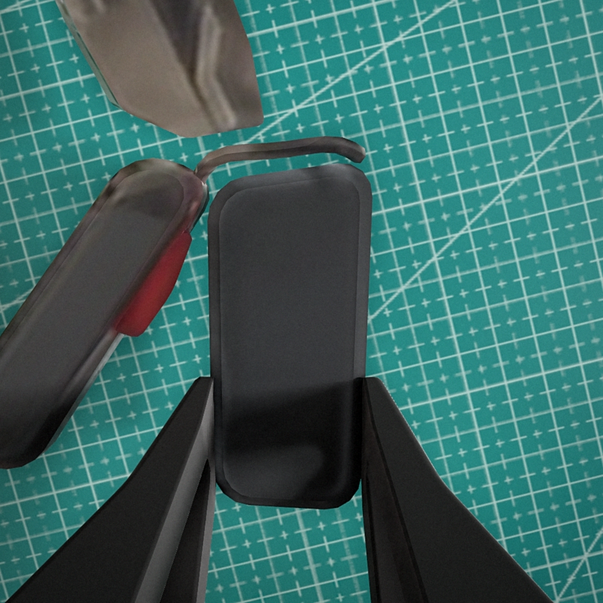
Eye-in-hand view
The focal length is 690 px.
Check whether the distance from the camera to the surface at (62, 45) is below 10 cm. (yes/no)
no

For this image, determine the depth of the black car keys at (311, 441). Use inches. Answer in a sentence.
Seen from the camera, the black car keys at (311, 441) lies at a depth of 5.0 in.

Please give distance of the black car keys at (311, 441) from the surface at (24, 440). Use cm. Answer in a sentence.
In the real scene, the black car keys at (311, 441) and the surface at (24, 440) are separated by 5.5 cm, point to point.

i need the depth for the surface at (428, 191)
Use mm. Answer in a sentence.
From the viewpoint of this photo, the surface at (428, 191) is 171 mm away.

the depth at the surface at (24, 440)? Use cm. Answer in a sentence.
From where the picture was taken, the surface at (24, 440) is about 13.1 cm away.

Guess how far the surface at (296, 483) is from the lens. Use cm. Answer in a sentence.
The surface at (296, 483) lies at roughly 12.8 cm from the camera.

